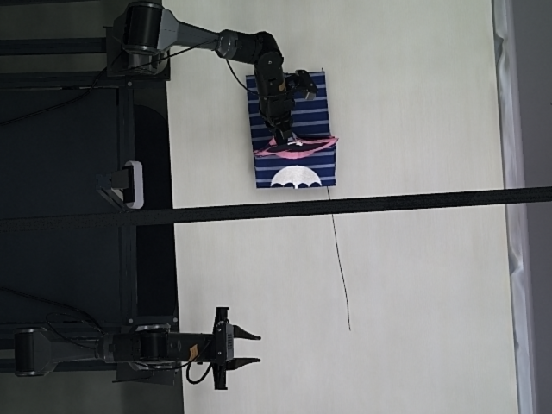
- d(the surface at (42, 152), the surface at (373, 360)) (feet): 3
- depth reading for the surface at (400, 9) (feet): 15
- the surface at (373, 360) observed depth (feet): 15
